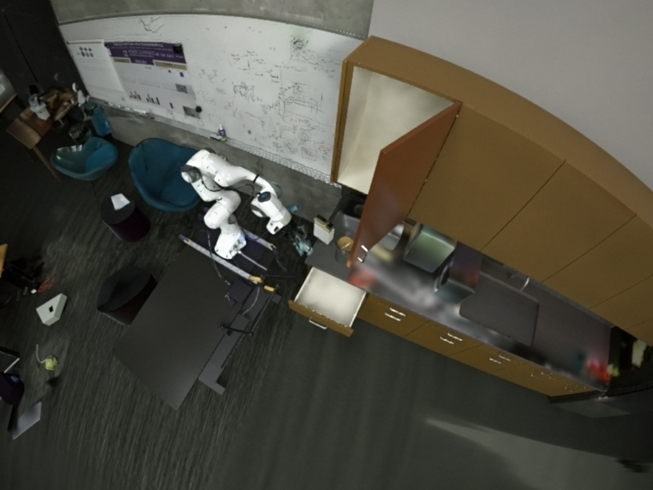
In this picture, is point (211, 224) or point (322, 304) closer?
point (211, 224)

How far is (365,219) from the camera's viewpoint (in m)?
1.074

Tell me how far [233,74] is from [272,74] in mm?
350

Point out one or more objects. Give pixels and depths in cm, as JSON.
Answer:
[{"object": "kitchen drawer", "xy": [344, 304], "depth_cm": 206.7}, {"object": "teal chair", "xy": [171, 187], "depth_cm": 279.2}, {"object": "wall cupboard door", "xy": [383, 204], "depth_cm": 111.8}]

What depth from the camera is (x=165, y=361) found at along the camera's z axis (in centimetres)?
157.1

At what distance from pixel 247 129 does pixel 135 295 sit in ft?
5.576

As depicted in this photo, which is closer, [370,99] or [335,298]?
[370,99]

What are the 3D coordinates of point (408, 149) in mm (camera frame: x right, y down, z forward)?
(253, -295, 883)

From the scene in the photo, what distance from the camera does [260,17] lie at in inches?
55.09

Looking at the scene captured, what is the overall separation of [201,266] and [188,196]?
118.1 centimetres

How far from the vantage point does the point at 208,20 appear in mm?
1518

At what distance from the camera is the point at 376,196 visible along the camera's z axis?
986 millimetres

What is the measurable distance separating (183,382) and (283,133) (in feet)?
6.117

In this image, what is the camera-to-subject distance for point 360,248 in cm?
135.6

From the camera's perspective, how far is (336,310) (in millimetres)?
2043

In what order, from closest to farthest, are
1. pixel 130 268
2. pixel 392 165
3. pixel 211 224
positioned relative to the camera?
pixel 392 165, pixel 211 224, pixel 130 268

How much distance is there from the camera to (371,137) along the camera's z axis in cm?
167.7

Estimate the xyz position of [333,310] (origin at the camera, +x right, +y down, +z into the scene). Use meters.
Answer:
(0.049, 0.450, 2.042)
